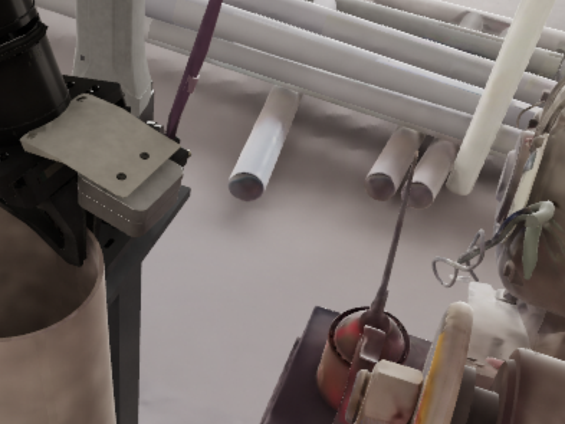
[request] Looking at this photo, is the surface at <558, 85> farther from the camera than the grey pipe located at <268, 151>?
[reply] nope
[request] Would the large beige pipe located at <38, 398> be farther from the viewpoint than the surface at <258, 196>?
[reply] nope
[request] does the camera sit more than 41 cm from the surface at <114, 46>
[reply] yep
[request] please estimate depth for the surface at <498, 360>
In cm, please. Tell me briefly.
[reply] The depth is 52.7 cm.
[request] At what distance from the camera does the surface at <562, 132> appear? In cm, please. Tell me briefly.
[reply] Around 51.3 cm.
